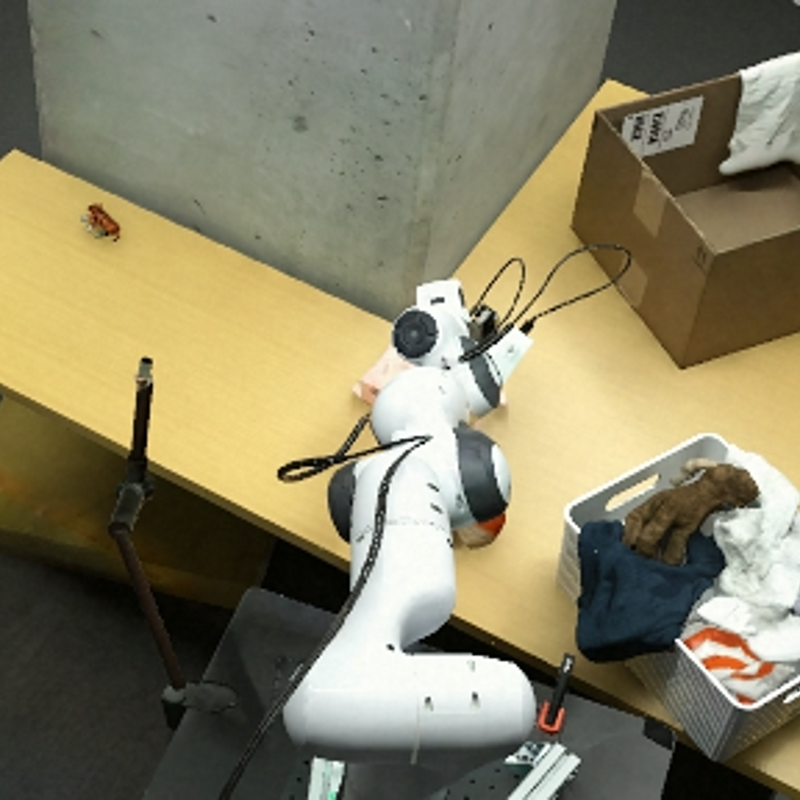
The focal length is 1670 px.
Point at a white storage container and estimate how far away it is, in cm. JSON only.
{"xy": [737, 729], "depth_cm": 216.8}
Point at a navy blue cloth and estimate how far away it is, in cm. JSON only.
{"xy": [626, 620], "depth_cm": 219.0}
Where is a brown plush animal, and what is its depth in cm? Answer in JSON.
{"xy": [662, 509], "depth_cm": 232.3}
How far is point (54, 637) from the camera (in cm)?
317.2
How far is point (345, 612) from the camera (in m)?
1.677
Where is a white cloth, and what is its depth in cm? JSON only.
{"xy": [776, 106], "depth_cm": 284.7}
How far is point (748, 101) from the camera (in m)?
2.822
